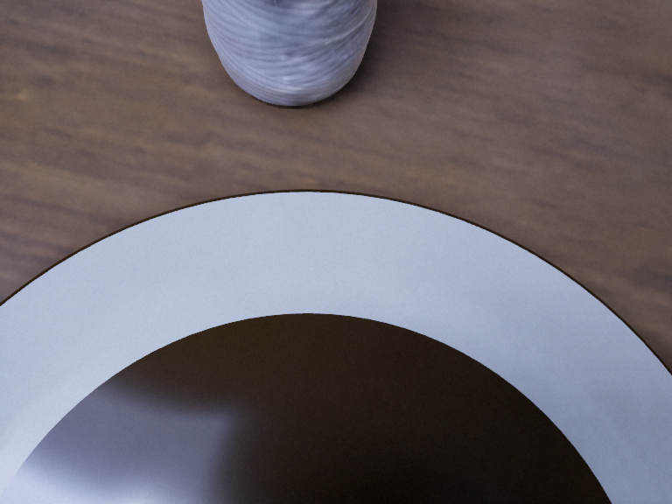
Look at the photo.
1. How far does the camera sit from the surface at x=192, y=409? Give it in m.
0.193 m.
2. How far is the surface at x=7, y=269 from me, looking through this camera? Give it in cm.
22.0 cm.
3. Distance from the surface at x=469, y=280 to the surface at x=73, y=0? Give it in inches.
6.4 in.
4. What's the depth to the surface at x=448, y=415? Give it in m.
0.195 m.
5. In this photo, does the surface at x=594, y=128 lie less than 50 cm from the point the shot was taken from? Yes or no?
Yes.
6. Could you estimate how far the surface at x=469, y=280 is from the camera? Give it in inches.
8.3 in.
